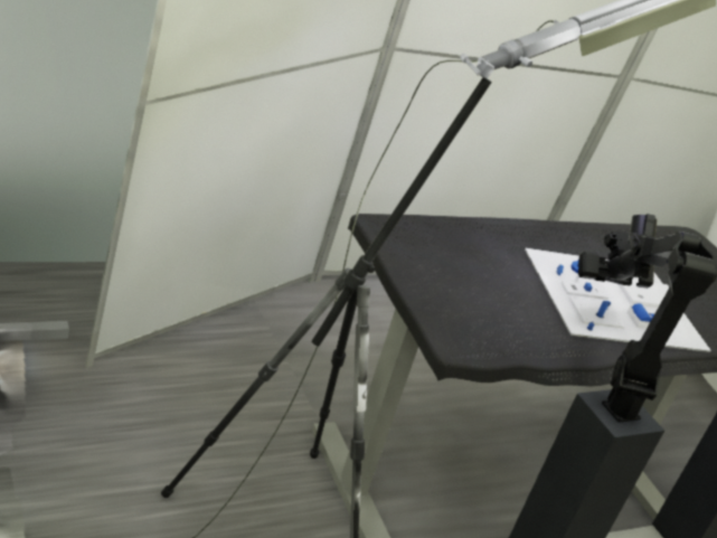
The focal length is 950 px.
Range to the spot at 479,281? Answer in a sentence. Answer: The spot at 479,281 appears at a camera distance of 2.34 m.
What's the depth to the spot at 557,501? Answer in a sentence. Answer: In this image, the depth of the spot at 557,501 is roughly 2.11 m.
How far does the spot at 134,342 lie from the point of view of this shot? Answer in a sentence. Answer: From the viewpoint of this photo, the spot at 134,342 is 2.95 m away.
